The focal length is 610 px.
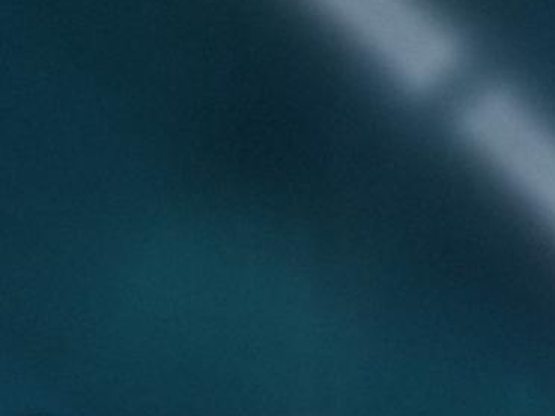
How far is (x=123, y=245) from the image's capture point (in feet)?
0.913

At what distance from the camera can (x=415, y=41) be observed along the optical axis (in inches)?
8.91

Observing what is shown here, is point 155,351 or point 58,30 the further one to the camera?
point 155,351

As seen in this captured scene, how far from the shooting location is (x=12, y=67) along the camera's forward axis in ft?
0.804

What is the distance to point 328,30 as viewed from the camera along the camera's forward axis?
227mm

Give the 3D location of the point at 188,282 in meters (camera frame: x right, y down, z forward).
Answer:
(-0.042, 0.035, 0.284)

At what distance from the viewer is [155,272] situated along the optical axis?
28.3 cm

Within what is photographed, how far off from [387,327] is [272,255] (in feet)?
0.207

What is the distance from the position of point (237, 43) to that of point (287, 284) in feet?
0.361

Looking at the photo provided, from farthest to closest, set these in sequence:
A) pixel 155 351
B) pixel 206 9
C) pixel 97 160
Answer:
pixel 155 351 → pixel 97 160 → pixel 206 9

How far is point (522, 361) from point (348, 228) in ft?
0.338

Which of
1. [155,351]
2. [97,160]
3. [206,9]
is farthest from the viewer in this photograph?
[155,351]

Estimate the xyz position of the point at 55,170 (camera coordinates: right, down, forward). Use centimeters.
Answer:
(-9.9, -1.7, 26.4)

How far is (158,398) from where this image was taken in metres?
0.318

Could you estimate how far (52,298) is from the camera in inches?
11.66

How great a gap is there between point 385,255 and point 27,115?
16.6 cm

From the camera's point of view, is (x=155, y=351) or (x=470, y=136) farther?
(x=155, y=351)

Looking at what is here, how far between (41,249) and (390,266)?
0.163 meters

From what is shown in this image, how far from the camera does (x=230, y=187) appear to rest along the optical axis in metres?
0.260

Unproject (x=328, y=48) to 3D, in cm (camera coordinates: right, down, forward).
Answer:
(1.9, -6.1, 23.0)

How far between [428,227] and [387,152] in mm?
38

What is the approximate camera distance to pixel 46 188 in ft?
0.882

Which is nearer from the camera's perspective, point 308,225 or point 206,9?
point 206,9
